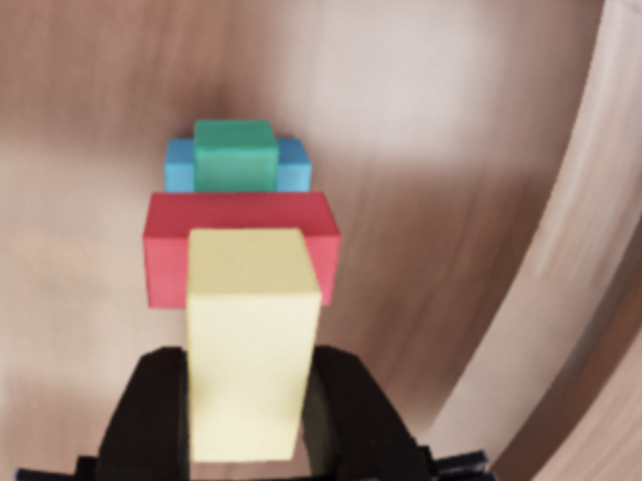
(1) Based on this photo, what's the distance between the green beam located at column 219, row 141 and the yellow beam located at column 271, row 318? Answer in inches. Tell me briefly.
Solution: Close to 3.3 inches.
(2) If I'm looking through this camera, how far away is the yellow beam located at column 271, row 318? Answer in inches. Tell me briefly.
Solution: Depth: 4.4 inches.
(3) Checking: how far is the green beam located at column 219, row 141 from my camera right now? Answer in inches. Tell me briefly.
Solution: Around 6.8 inches.
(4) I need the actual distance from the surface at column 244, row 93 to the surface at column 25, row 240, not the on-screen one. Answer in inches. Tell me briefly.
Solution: 5.3 inches
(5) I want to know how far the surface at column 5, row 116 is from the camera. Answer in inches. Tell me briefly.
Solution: The depth is 7.8 inches.
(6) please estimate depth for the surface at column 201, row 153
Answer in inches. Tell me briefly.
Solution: It's 6.6 inches away.
